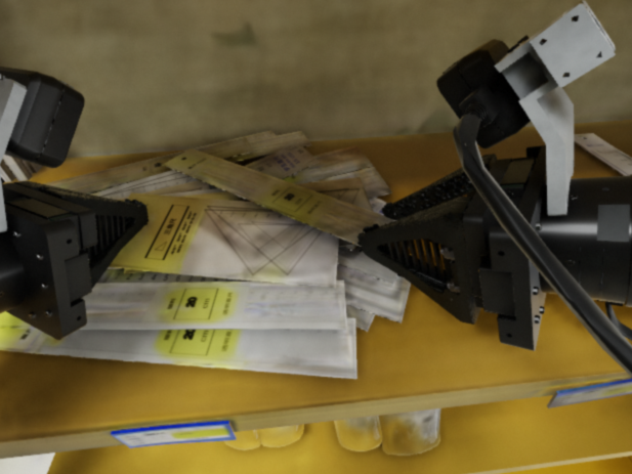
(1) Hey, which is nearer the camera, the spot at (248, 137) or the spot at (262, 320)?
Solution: the spot at (262, 320)
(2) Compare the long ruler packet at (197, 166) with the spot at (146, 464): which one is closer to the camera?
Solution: the long ruler packet at (197, 166)
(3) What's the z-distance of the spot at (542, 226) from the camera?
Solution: 14.4 cm
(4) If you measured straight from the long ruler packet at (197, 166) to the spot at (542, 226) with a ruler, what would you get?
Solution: 27.6 cm
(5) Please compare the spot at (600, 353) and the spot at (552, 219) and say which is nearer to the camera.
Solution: the spot at (552, 219)
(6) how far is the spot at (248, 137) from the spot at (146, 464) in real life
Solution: 41.7 cm
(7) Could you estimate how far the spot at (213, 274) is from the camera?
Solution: 22.5 cm
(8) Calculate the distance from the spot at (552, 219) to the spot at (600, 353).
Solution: 12.2 cm
